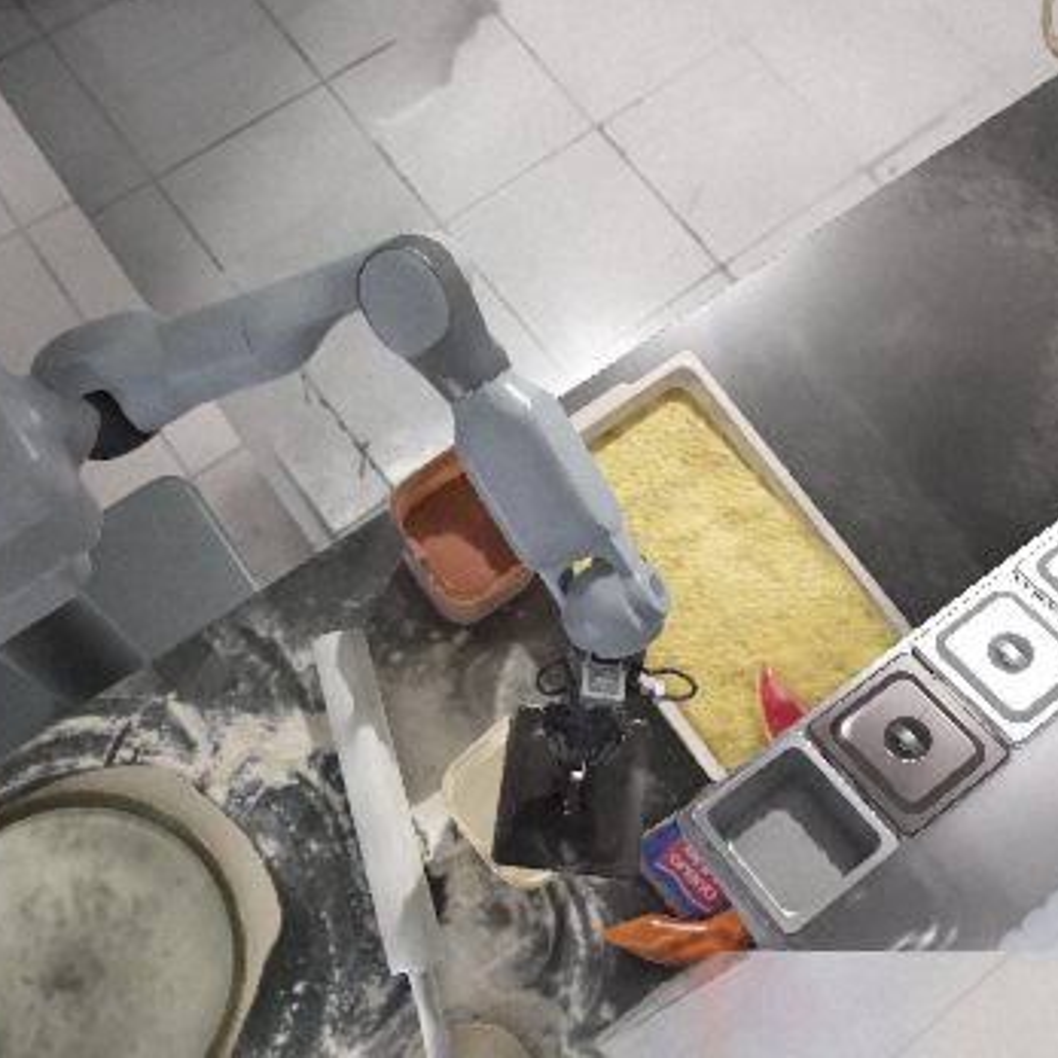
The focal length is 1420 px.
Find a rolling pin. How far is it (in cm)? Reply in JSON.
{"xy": [355, 699], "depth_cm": 175.5}
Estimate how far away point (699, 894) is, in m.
1.752
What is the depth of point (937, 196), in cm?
216.7
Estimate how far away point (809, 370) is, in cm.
204.7
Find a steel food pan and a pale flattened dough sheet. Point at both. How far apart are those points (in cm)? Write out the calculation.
Steel food pan: pixel (836, 836), depth ≈ 159.4 cm
Pale flattened dough sheet: pixel (254, 897), depth ≈ 172.5 cm
Gap in the image plane ≈ 69.6 cm
Depth gap = 172.5 - 159.4 = 13.1 cm
Total distance = √(gap in the image plane² + depth gap²) = √(69.6² + 13.1²) = 70.8 cm
